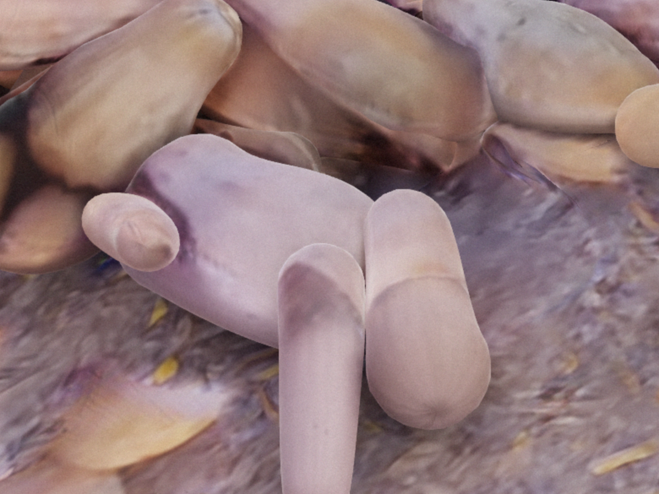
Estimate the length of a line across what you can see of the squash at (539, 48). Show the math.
Actual size ≈ 12.3 cm
Edges: (508, 121), (559, 2)
Size in the image = √((559 − 508)² + (121 − 2)²) = 129 px
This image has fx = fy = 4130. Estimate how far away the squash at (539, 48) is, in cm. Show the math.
Distance from the camera = focal length × actual size / size in the image = 4130 × 12.3 / 129 = 393.8 cm
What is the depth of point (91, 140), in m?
3.988
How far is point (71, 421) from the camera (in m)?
3.919
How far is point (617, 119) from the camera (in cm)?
382.5
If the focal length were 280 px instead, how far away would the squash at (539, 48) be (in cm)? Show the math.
Distance from the camera = focal length × actual size / size in the image = 280 × 12.3 / 129 = 26.7 cm
